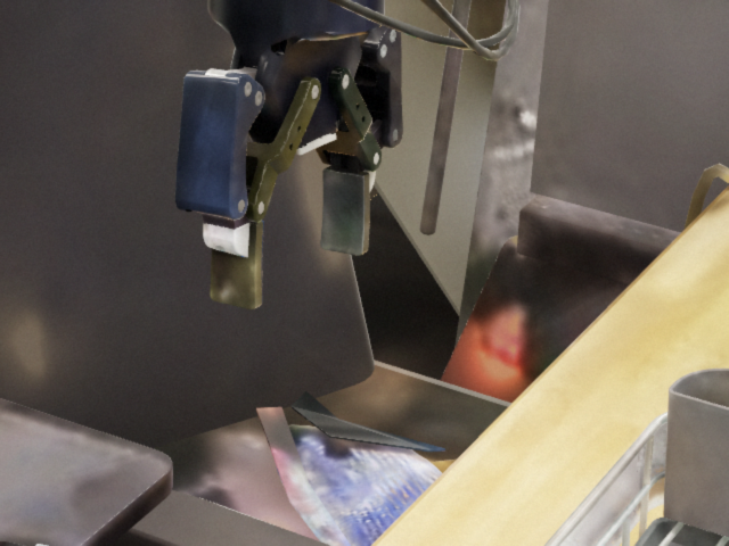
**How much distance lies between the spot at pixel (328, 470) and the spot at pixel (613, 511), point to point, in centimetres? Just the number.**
50.5

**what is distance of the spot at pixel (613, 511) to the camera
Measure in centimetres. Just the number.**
160.6

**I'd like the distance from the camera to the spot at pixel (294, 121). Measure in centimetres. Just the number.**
110.6

